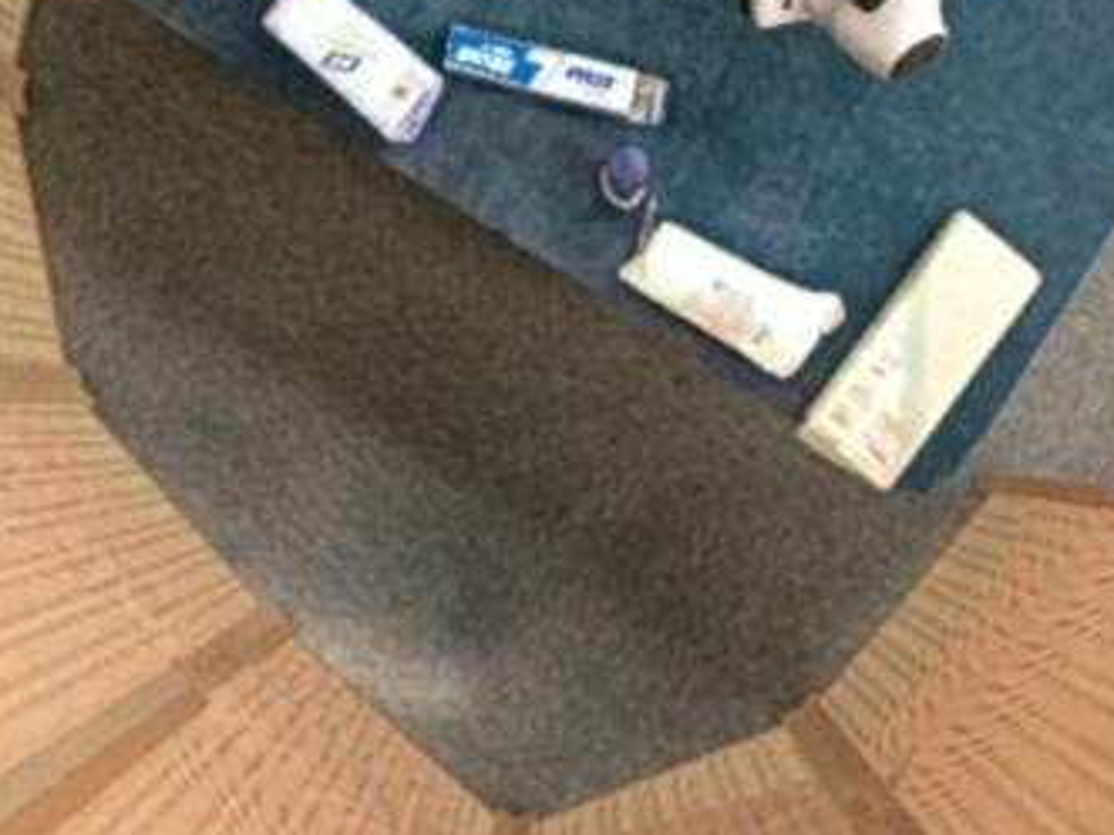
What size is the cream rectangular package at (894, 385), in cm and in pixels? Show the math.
True size ≈ 32.3 cm
Opposite edges: (837, 464), (1000, 242)
Apparent size = √((1000 − 837)² + (464 − 242)²) = 275 px
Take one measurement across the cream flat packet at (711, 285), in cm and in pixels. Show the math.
True size ≈ 24.3 cm
Opposite edges: (639, 246), (817, 342)
Apparent size = √((817 − 639)² + (342 − 246)²) = 202 px
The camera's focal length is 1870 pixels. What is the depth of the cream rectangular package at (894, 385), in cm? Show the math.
Distance = focal length × true size ÷ apparent size = 1870 × 32.3 ÷ 275 = 219.6 cm
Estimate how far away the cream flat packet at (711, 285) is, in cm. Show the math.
Distance = focal length × true size ÷ apparent size = 1870 × 24.3 ÷ 202 = 225.0 cm
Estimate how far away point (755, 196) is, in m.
2.273
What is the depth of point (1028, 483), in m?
2.769
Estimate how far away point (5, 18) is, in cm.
293.7
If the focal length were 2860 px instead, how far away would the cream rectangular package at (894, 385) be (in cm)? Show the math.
Distance = focal length × true size ÷ apparent size = 2860 × 32.3 ÷ 275 = 335.9 cm
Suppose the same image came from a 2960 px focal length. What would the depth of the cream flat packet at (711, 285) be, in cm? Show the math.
Distance = focal length × true size ÷ apparent size = 2960 × 24.3 ÷ 202 = 356.1 cm
